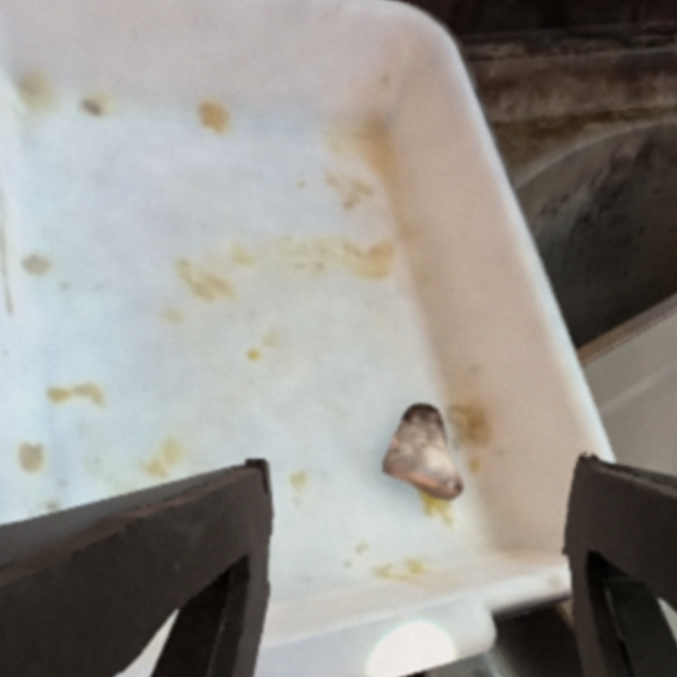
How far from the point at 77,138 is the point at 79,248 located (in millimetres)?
63

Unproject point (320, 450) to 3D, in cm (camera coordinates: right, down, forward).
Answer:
(-0.7, 5.1, 26.7)

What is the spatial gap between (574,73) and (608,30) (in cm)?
3.6

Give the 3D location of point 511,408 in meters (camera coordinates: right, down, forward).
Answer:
(0.081, 0.033, 0.269)

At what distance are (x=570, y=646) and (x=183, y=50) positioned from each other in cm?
42.3

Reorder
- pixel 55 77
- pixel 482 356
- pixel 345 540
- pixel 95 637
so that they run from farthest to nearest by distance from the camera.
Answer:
pixel 55 77
pixel 482 356
pixel 345 540
pixel 95 637

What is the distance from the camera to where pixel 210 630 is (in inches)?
2.61

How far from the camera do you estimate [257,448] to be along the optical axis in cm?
26.1

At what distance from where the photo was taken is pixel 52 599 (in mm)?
34

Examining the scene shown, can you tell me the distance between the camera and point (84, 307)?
0.908 ft

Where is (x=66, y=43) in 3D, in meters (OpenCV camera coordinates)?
(-0.121, -0.130, 0.314)

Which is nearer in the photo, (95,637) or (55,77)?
(95,637)

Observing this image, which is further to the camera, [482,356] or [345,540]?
[482,356]

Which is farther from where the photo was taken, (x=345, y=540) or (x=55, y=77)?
(x=55, y=77)

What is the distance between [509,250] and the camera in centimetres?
28.3

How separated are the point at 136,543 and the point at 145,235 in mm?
277

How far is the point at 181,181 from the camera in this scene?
324mm

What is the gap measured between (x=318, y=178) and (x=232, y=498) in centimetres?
30.0

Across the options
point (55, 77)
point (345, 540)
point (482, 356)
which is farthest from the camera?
point (55, 77)

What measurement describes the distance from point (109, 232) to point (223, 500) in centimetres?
26.1

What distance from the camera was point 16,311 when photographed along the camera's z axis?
0.254 meters

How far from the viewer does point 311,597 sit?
222mm

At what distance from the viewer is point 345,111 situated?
0.366 m
